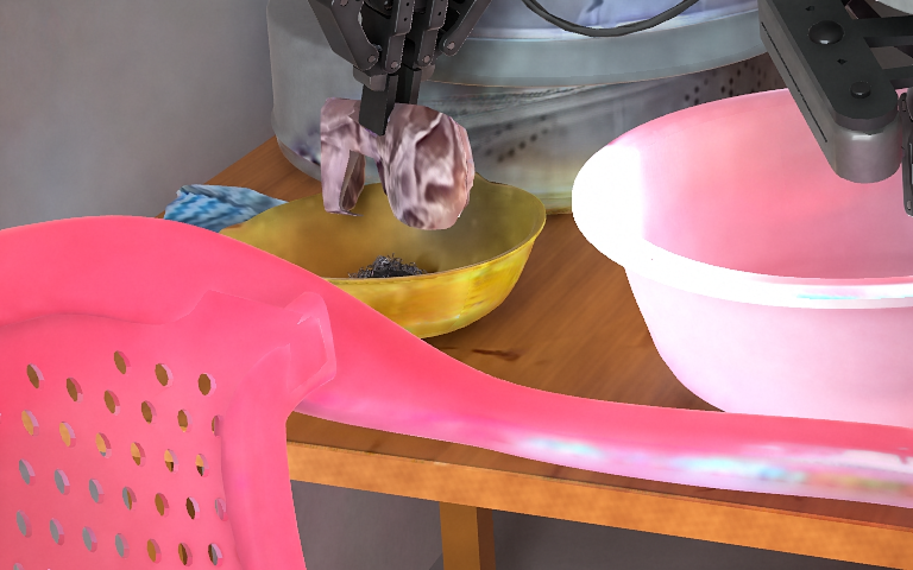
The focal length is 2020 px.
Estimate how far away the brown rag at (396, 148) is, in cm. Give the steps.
Physical size ≈ 6.1 cm
Endpoints: (391, 208), (401, 103)
Size in the image = √((401 − 391)² + (208 − 103)²) = 105 px
Distance = focal length × physical size ÷ size in the image = 2020 × 6.1 ÷ 105 = 117.4 cm
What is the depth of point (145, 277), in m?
0.782
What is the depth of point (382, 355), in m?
0.893
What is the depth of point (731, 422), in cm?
90.8
